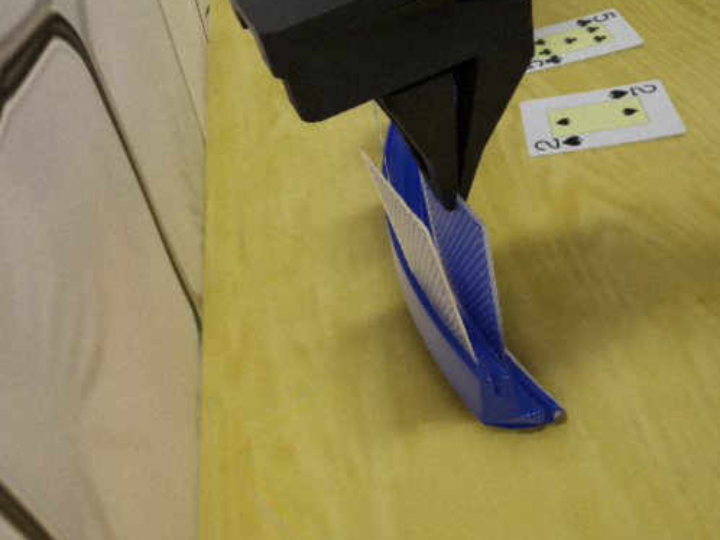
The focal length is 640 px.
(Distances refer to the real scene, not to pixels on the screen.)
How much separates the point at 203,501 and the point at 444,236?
159 mm

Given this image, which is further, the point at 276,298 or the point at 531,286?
the point at 276,298

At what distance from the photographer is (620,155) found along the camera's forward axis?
0.383m

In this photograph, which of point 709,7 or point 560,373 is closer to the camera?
point 560,373

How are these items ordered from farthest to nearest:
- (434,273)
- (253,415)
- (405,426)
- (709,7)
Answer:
(709,7) > (253,415) > (405,426) > (434,273)

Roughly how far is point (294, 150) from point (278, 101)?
83 millimetres

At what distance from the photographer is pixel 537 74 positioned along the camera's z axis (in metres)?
0.466

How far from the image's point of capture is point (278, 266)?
0.384 meters

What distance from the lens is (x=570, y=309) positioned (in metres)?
0.313

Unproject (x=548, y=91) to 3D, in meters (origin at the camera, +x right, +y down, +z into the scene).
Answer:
(0.130, -0.124, 0.447)

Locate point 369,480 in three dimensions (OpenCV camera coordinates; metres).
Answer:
(0.004, 0.089, 0.275)

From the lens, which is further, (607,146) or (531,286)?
(607,146)

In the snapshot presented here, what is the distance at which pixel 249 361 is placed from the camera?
336mm

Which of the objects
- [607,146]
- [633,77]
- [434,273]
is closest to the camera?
[434,273]

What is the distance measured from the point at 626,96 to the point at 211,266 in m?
0.288

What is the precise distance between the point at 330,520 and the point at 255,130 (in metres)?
0.330

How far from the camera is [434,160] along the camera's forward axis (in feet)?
0.695

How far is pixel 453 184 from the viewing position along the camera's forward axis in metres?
0.230

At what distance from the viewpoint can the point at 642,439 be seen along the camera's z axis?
0.262m

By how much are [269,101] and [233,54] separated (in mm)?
125

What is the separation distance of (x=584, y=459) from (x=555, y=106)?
0.833 ft

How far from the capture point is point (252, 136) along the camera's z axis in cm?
50.1

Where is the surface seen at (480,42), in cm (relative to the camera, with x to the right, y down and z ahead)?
(3.3, -6.3, 17.8)
